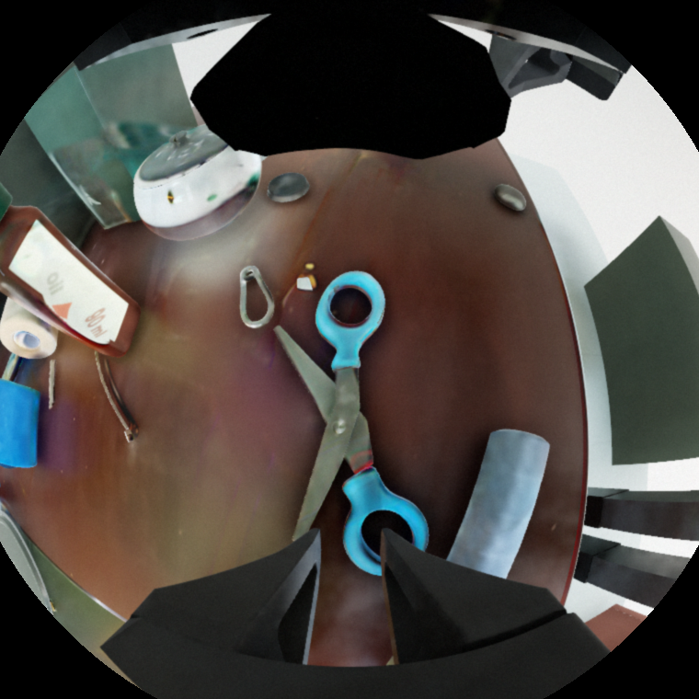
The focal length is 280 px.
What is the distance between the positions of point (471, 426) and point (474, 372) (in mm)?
27

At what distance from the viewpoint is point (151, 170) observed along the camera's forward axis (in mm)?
106

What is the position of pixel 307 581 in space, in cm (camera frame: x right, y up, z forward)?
(-1.4, -7.9, 7.0)

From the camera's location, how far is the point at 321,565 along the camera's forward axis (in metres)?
0.099

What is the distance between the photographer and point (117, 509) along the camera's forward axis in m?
0.101

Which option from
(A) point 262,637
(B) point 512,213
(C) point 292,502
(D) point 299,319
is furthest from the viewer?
(B) point 512,213

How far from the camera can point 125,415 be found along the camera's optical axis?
121 millimetres

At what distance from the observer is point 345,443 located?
0.364 feet

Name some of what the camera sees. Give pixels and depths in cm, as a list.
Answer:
- brown bottle (55, 282): 7.1 cm
- silver carabiner (270, 307): 13.7 cm
- blue handled scissors (338, 417): 11.5 cm
- dark grey teapot lid (174, 157): 10.7 cm

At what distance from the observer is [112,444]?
0.114 meters

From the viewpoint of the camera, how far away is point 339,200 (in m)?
0.169

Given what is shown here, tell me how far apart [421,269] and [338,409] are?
9.1cm

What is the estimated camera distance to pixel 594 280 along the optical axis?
0.955 m

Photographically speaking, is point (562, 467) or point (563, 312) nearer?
point (562, 467)

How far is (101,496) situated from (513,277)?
0.960ft

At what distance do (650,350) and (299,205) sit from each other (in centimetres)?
130.8

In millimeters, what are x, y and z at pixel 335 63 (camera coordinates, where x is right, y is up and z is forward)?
(-1, 18, 11)

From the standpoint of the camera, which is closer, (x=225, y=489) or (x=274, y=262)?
(x=225, y=489)
